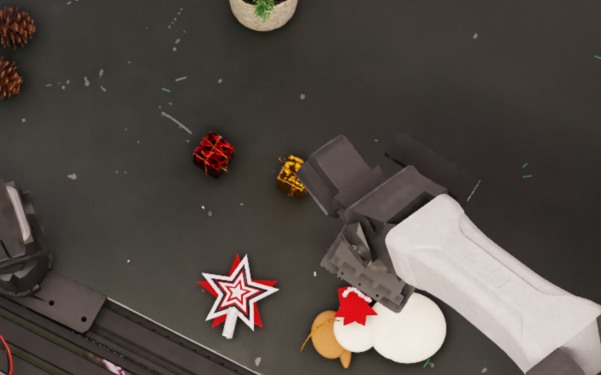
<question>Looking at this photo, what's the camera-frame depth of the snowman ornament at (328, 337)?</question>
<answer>1.14 metres.</answer>
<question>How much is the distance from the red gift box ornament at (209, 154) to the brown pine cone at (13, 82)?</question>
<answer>The distance is about 0.24 metres.</answer>
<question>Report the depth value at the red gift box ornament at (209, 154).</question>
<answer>The depth is 1.18 metres.</answer>
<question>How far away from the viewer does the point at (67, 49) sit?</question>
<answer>Depth: 1.26 metres.</answer>
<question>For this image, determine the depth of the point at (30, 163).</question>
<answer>Looks like 1.21 metres.</answer>
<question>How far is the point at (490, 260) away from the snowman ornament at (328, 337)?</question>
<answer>~0.37 metres</answer>
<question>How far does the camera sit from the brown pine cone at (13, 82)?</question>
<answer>That's 1.21 metres.</answer>
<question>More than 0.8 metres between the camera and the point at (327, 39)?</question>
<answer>Yes.</answer>
